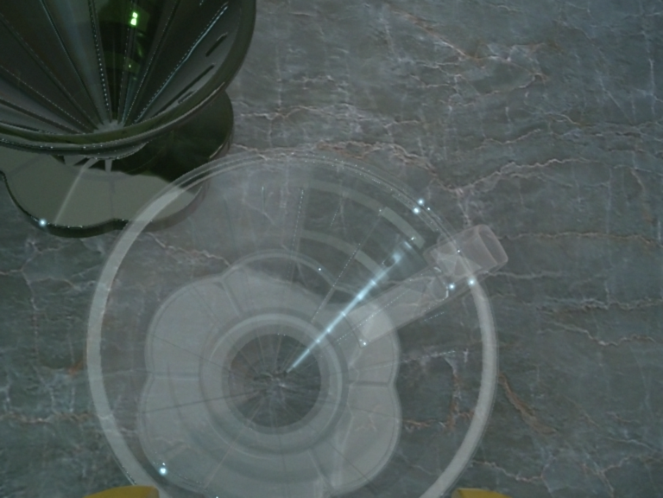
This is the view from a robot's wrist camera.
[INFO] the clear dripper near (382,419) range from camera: 20cm
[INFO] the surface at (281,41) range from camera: 30cm
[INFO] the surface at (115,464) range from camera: 23cm
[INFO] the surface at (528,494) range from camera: 25cm
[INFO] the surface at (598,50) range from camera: 33cm
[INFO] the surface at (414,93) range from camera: 30cm
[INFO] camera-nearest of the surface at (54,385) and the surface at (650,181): The surface at (54,385)
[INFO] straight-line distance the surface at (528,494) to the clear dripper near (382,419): 9cm
